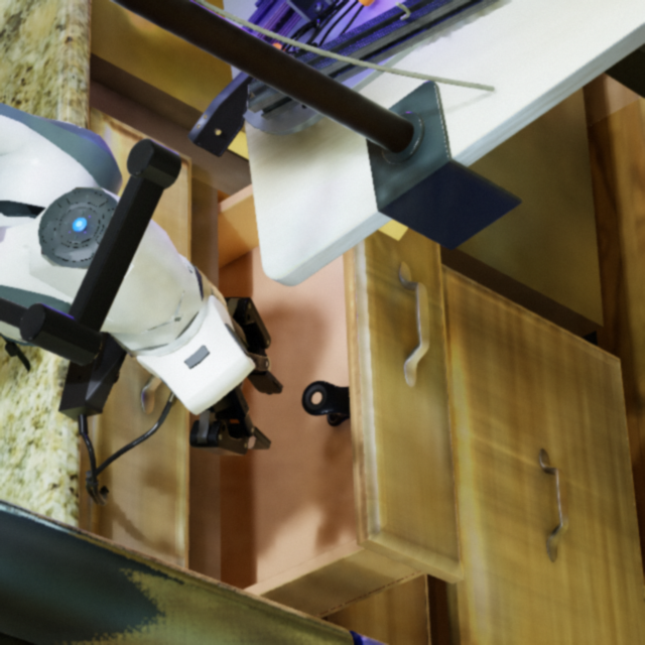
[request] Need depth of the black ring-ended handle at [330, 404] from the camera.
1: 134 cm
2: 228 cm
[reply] 2
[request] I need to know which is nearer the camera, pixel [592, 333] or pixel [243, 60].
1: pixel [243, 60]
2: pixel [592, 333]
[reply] 1
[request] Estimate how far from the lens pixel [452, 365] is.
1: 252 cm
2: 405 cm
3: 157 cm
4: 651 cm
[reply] 1
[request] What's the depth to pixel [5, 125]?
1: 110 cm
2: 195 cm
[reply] 2
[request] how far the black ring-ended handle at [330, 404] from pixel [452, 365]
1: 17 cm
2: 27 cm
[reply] 2
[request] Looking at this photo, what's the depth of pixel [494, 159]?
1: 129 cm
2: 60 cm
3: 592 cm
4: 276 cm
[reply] 4
